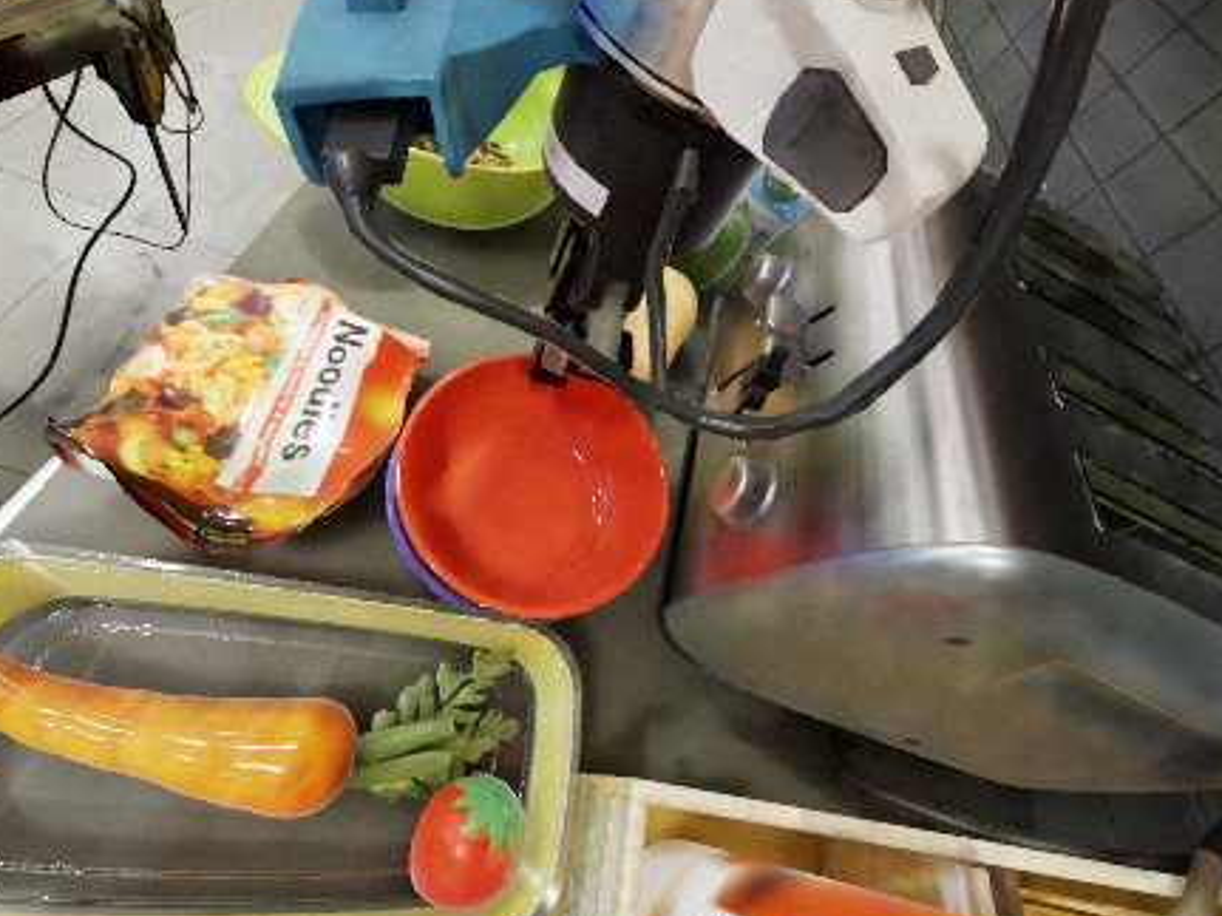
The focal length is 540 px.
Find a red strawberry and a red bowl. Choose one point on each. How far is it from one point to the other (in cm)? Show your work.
Red strawberry: at (472, 809), depth ≈ 21.7 cm
Red bowl: at (582, 469), depth ≈ 33.5 cm
Offset in the image plane ≈ 12.9 cm
Depth offset = 33.5 - 21.7 = 11.8 cm
Straight-line distance = √(offset in the image plane² + depth offset²) = √(12.9² + 11.8²) = 17.5 cm
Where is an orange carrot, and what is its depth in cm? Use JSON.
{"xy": [299, 744], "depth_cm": 21.0}
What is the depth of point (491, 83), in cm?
12.6
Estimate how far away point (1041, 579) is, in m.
0.171
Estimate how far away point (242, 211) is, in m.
1.356
